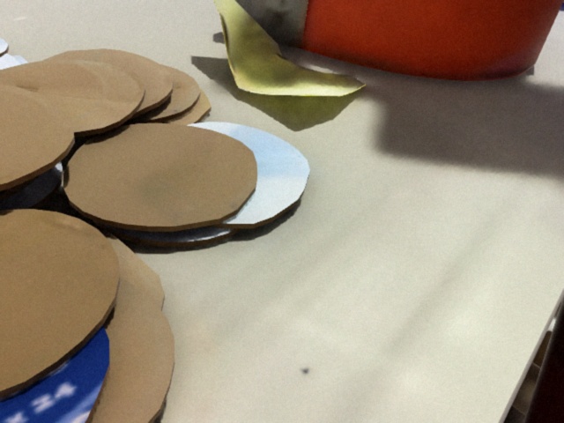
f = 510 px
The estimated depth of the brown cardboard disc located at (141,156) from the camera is 16.0 cm.
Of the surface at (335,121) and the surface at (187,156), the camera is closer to the surface at (187,156).
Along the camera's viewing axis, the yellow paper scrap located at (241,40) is 22.4 cm out.
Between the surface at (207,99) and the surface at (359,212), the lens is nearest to the surface at (359,212).
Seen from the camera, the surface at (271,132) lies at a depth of 19.6 cm.
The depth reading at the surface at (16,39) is 23.6 cm.
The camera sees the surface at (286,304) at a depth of 13.0 cm.
